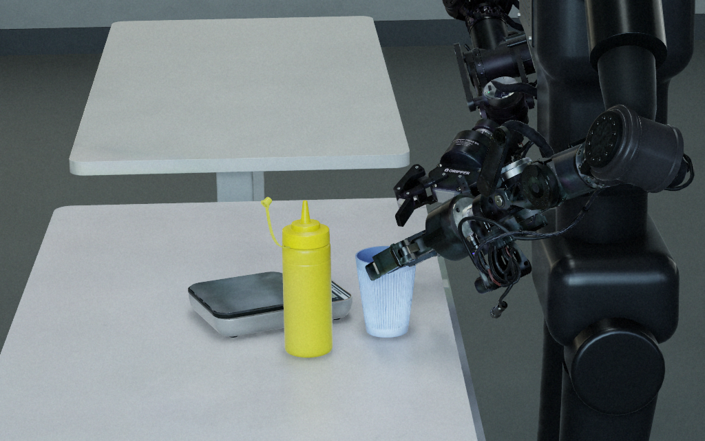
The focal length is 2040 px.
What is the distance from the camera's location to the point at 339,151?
3.600 metres

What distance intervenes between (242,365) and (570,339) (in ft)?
1.427

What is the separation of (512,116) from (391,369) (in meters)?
0.499

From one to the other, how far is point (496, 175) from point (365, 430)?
34.4 cm

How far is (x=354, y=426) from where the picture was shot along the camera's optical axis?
2.425 m

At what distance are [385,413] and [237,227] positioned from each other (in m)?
0.786

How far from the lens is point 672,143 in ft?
7.506

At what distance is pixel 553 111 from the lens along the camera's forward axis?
2.639 metres

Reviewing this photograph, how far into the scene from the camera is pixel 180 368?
8.582 ft

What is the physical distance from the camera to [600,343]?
2.642 meters

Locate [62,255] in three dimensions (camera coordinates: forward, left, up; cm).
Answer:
(306.3, 43.6, -5.3)

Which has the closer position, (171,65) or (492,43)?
(492,43)

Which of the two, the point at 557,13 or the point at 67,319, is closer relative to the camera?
the point at 557,13

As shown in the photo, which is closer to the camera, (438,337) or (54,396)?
(54,396)

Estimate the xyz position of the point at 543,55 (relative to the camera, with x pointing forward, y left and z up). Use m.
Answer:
(2.569, -0.241, 0.208)

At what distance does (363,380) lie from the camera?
2.565 metres

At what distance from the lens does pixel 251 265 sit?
3.005 metres
